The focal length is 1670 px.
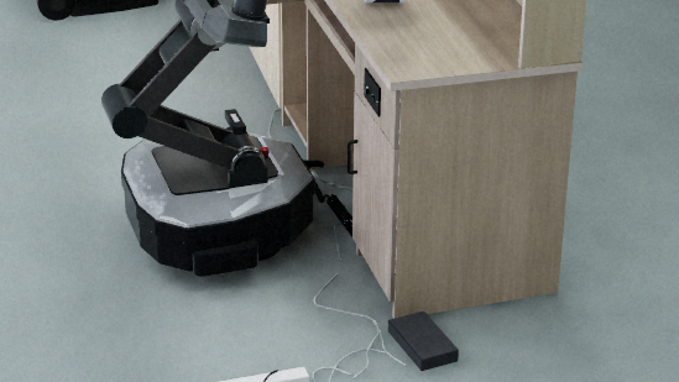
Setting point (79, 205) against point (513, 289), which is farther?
point (79, 205)

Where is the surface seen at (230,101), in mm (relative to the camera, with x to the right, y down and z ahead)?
(-367, -300, 5630)

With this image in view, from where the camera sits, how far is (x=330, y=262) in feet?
15.62

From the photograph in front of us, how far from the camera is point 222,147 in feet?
15.14

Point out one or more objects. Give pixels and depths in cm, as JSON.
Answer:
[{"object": "cupboard door", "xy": [371, 171], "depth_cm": 447.6}]

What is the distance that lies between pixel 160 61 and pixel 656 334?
1529 millimetres

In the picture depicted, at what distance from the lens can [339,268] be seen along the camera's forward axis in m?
4.73

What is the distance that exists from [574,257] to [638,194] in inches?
17.20

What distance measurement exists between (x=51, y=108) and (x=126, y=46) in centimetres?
52.8

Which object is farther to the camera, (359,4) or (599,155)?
(599,155)

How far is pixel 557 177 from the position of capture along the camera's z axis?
174.56 inches

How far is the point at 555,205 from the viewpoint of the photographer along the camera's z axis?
4.48 metres

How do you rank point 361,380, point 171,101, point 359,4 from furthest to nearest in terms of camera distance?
point 171,101, point 359,4, point 361,380

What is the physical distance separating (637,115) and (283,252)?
1.45 metres

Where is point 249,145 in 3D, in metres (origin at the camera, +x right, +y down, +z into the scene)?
(-0.253, -0.128, 4.682)

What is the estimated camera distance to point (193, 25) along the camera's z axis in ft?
14.48

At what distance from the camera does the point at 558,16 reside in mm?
4172

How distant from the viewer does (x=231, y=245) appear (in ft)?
15.13
